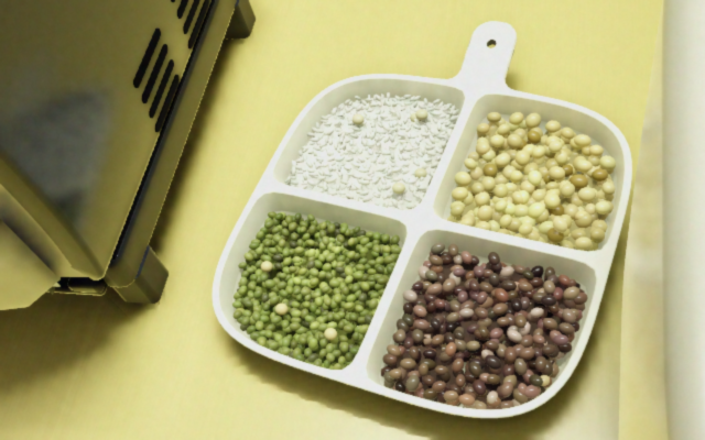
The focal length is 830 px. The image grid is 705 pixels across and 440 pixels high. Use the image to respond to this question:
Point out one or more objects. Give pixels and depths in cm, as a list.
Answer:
- white divided snack tray [473, 99]: 39.5 cm

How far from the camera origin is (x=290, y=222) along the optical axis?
388 mm

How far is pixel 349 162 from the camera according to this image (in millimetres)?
402

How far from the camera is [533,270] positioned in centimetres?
34.6

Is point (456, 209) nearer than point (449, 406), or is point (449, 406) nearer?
point (449, 406)

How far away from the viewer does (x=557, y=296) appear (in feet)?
1.103

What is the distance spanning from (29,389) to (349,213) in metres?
0.166

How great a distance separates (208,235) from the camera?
1.334ft

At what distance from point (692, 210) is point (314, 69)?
0.307 m

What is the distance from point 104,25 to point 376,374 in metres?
0.179

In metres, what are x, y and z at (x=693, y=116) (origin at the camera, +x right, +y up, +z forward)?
(0.077, 0.024, 0.188)

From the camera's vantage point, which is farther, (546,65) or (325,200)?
(546,65)

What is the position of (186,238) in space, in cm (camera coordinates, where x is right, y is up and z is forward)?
(-8.2, -0.9, 40.9)

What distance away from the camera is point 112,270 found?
358 mm

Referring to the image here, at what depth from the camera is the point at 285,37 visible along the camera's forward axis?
476mm

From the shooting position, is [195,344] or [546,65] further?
[546,65]

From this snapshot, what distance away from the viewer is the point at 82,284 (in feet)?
1.194

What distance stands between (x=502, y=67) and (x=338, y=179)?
0.096 metres
